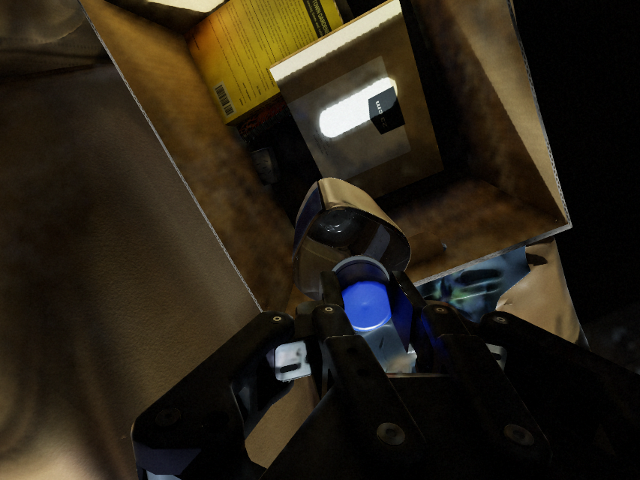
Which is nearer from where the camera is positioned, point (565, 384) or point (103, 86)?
point (565, 384)

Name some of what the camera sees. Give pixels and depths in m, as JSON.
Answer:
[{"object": "small cardboard box", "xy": [381, 114], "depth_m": 0.448}]

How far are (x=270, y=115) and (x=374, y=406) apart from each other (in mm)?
485

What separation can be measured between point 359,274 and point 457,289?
59.6 cm

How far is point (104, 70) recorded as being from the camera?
0.355 meters

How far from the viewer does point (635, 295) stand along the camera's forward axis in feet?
4.615

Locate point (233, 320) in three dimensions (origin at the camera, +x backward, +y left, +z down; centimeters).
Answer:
(-40.2, 10.3, 9.6)

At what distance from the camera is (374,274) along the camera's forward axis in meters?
0.158

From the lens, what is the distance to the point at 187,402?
7.9 cm

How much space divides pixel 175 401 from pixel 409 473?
5.3 centimetres

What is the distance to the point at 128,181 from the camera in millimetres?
333

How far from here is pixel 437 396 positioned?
0.288ft

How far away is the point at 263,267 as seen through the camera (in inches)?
16.62

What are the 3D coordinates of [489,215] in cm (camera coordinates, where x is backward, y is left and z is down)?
(-40.8, -19.6, -2.8)

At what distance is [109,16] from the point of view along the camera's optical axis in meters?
0.320

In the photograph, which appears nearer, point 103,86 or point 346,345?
point 346,345

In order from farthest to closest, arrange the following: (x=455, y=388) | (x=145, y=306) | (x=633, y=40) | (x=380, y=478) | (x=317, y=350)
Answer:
(x=633, y=40) > (x=145, y=306) > (x=317, y=350) > (x=455, y=388) > (x=380, y=478)

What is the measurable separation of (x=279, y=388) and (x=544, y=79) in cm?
125.7
